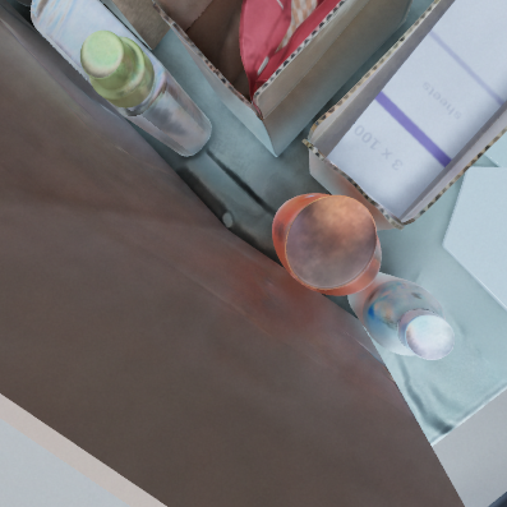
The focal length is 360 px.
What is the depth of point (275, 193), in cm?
46.5
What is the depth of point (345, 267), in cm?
17.3
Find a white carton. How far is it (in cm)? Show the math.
Pixel: (383, 141)
Endpoints: (407, 57), (482, 125)
Apparent size = √((482 − 407)² + (125 − 57)²) = 101 px
Real size ≈ 8.8 cm
Depth = focal length × real size ÷ apparent size = 360 × 8.8 ÷ 101 = 31.4 cm
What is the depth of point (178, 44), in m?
0.453
